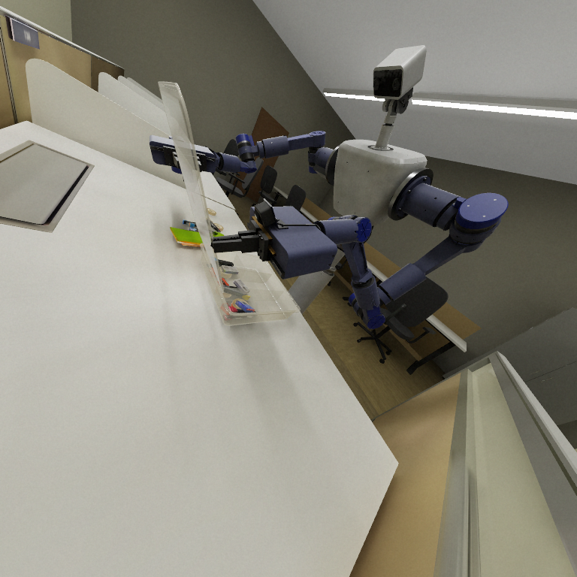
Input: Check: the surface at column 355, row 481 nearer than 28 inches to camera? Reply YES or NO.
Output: YES.
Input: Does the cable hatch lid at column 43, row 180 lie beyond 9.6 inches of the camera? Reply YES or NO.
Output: YES.
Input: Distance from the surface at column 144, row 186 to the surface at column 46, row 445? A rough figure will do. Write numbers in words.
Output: Thirty-five inches.
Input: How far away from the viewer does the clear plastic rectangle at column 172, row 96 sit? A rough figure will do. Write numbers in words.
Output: Seven inches.
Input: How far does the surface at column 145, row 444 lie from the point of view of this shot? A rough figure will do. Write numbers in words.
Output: Nine inches.
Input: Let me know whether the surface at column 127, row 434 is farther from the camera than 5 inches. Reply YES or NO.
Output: YES.
